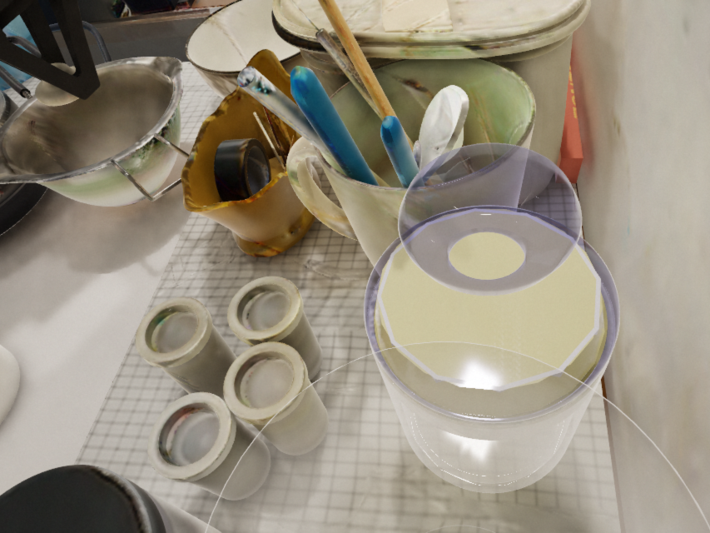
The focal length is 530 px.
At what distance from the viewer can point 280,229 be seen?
311 millimetres

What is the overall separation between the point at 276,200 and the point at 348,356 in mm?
91

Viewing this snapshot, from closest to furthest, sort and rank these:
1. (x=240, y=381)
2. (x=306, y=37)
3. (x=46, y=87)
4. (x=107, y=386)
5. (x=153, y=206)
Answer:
(x=240, y=381) < (x=306, y=37) < (x=107, y=386) < (x=46, y=87) < (x=153, y=206)

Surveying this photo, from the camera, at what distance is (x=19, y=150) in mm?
356

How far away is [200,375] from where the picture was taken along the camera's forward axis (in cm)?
24.7

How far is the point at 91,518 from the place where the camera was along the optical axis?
0.524 feet

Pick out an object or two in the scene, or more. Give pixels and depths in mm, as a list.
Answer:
- blue faceted stick (320,117): 178 mm
- metal pot (55,153): 380 mm

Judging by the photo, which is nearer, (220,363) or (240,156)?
(220,363)

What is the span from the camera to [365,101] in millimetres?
255

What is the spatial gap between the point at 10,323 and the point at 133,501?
22.9 cm

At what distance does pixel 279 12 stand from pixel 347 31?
0.187 feet

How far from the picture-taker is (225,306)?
0.309 m

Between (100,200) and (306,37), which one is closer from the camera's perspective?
(306,37)

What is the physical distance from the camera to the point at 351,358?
0.891ft

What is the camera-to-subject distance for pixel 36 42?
33.3cm

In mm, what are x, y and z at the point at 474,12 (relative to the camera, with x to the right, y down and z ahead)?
(54, -114, 233)

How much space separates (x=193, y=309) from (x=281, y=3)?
15.6 cm

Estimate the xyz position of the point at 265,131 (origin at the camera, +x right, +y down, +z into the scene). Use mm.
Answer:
(-59, -89, 350)
